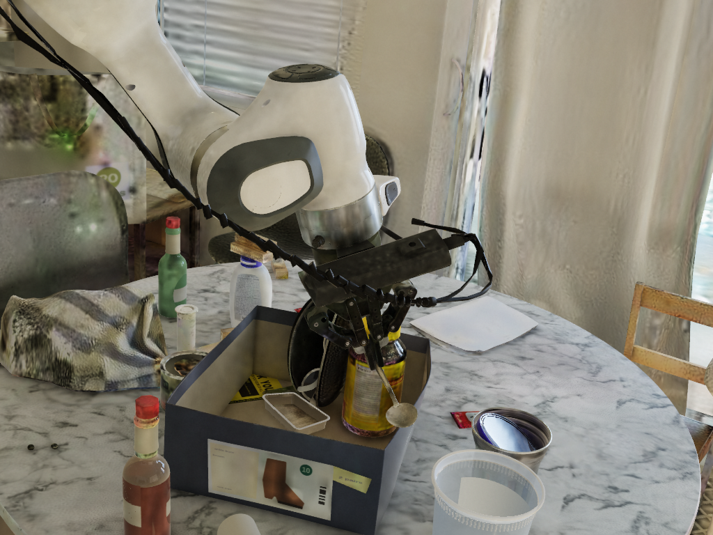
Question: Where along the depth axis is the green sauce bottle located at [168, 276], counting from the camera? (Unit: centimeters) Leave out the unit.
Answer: 142.8

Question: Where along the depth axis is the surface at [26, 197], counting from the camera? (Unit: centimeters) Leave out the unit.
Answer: 196.7

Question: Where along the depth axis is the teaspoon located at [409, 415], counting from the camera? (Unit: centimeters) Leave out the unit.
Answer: 90.4

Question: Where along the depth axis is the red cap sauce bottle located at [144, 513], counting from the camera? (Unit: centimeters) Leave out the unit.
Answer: 89.3

